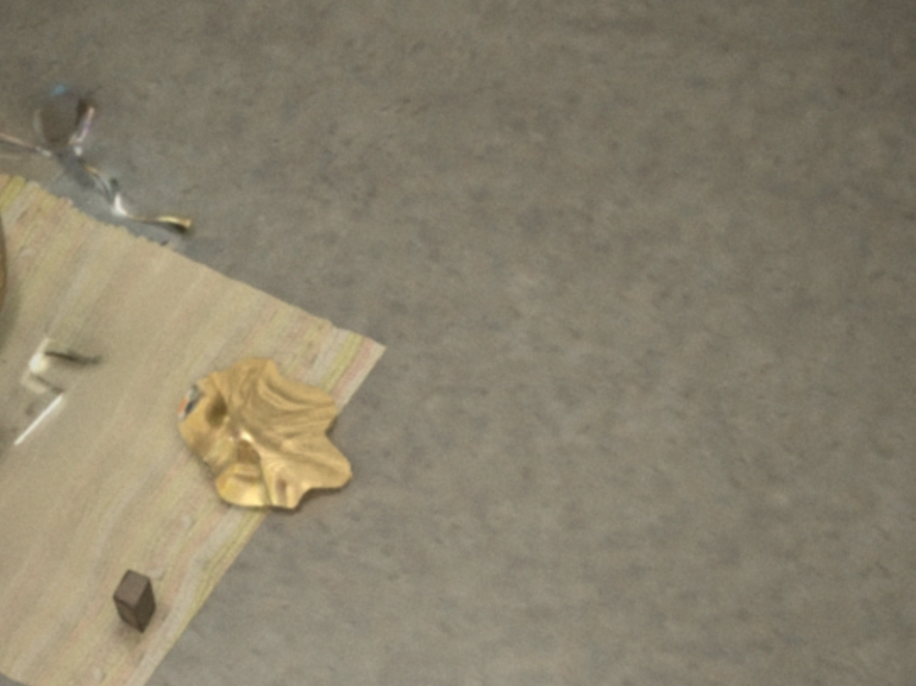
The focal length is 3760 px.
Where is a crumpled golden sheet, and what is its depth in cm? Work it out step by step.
Pixel: (285, 437)
Edge pixels: (203, 462), (335, 403)
Span in pixels = √((335 − 203)² + (462 − 403)²) = 145 px
Real span ≈ 16.3 cm
Depth = focal length × real span ÷ span in pixels = 3760 × 16.3 ÷ 145 = 422.7 cm
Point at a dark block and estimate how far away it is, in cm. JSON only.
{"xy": [143, 608], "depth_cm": 386.8}
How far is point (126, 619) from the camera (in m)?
3.889
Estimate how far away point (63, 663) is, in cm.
388.7
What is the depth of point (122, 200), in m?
4.191
